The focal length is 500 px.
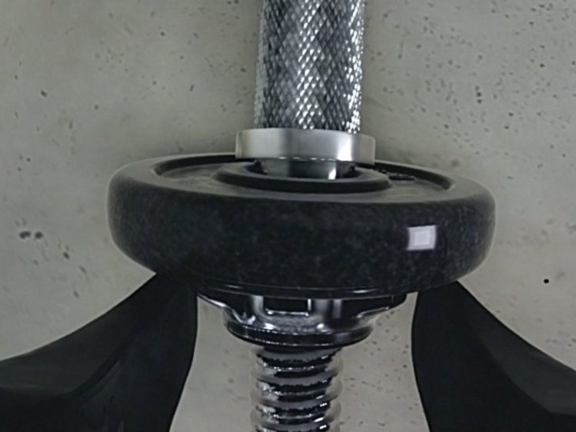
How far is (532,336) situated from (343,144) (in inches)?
4.57

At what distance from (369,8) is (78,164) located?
4.76 inches

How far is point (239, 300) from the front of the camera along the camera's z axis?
0.351 feet

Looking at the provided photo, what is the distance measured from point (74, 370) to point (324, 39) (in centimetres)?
8.4

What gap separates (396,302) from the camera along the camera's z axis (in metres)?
0.105

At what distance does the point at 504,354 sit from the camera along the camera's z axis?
0.251 ft

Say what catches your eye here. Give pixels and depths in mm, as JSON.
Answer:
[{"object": "black plate", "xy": [209, 243], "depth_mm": 78}]

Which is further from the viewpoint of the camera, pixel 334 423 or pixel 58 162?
pixel 58 162

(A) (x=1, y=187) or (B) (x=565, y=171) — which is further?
(A) (x=1, y=187)

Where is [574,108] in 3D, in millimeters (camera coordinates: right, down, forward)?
(98, -38, 148)

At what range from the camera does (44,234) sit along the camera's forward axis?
7.43 inches

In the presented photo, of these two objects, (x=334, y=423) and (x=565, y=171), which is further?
(x=565, y=171)

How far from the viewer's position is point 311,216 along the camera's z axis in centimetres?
7.5

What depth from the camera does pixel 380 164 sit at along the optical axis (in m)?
0.145

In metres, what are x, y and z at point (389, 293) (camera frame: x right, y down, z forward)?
(0.017, 0.013, 0.080)

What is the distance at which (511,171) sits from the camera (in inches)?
6.12

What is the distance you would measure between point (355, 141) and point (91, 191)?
118 mm

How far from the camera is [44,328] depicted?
19.9 centimetres
